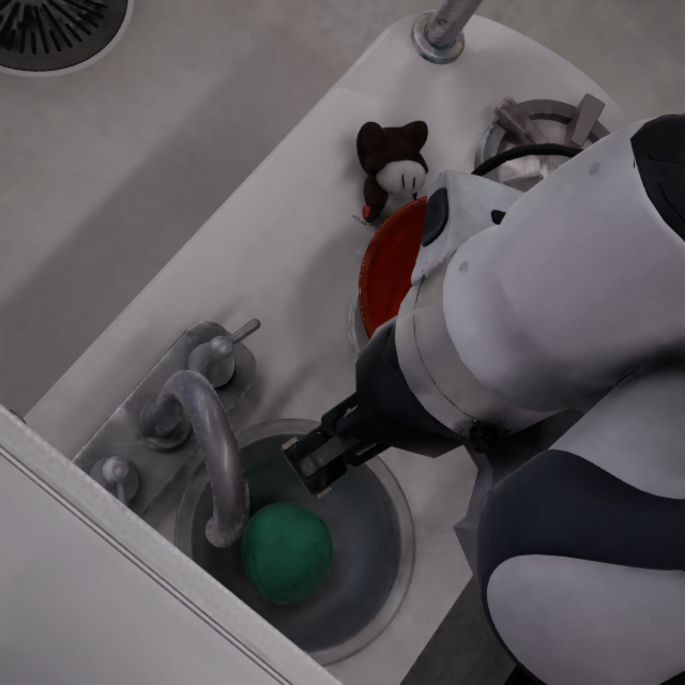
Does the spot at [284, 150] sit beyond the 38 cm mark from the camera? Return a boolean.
true
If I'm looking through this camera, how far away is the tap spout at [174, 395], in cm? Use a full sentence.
The camera sees the tap spout at [174, 395] at a depth of 62.5 cm.
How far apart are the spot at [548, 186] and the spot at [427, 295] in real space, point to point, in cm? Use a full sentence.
The real-world distance between the spot at [548, 186] and the spot at [427, 295] is approximately 8.9 cm.
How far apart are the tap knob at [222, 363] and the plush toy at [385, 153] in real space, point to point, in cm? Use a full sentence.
The distance of the tap knob at [222, 363] from the plush toy at [385, 153] is about 21.2 cm.
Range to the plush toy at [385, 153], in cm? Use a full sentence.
The distance between the lens and the plush toy at [385, 153] is 82.7 cm.
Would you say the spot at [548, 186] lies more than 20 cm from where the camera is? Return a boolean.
true
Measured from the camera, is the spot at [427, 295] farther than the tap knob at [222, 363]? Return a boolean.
false
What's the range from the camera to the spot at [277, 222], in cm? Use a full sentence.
The spot at [277, 222] has a depth from the camera of 82.2 cm.
